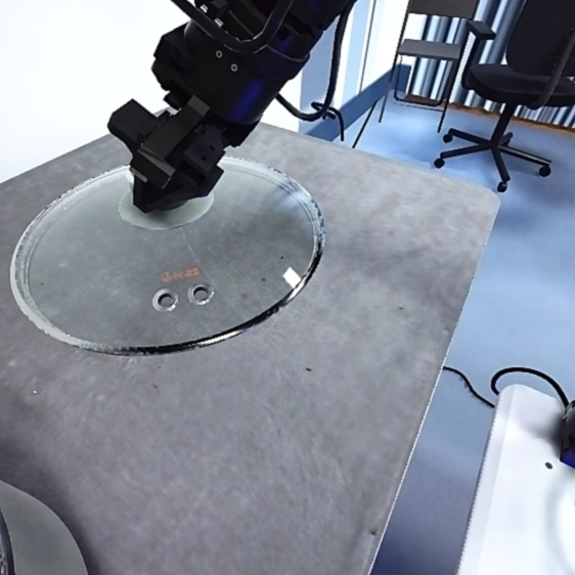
Is the clear glass lid at 255,241 more distant from the camera than 60 centimeters?
[1] Yes [2] No
[2]

distance camera the spot at pixel 165,366
[1] 41.8 centimeters [2] 67.3 centimeters
[1]

Guess how far the spot at pixel 432,490 is from the lens.
[1] 105.3 centimeters [2] 177.4 centimeters
[1]

How much distance lies between the spot at pixel 400,346 and the spot at pixel 165,366, point to point?
[1] 26.8 centimeters [2] 15.2 centimeters [3] 47.2 centimeters
[1]

Report the depth value at the spot at pixel 500,367.
[1] 132.5 centimeters [2] 62.2 centimeters [3] 601.5 centimeters [4] 282.4 centimeters
[1]

What depth does the camera see the spot at pixel 474,265 at?
[1] 162.7 centimeters [2] 94.6 centimeters [3] 32.0 centimeters [4] 55.0 centimeters
[4]

What margin of depth does the spot at pixel 65,564 have over the spot at pixel 188,58?
[1] 6.0 centimeters [2] 26.3 centimeters [3] 12.5 centimeters [4] 2.8 centimeters
[1]

